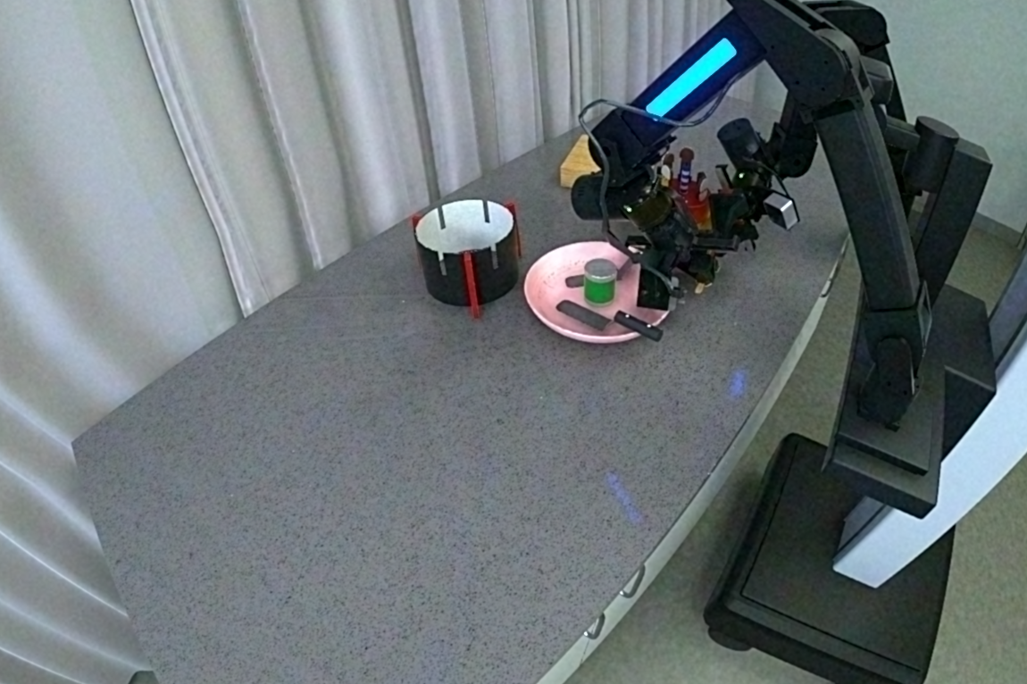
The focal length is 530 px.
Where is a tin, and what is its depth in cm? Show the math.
Position in the image: (603, 288)
Edges: (600, 258), (600, 307)
Size in the image = 307 - 258 = 49 px
Actual size ≈ 7.4 cm
Distance = focal length · actual size / size in the image = 530 · 7.4 / 49 = 80.0 cm
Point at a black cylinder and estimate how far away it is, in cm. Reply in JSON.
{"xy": [464, 277], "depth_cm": 76.9}
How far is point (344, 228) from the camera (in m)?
0.977
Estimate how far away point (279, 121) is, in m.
0.792
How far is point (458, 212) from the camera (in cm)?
86.6
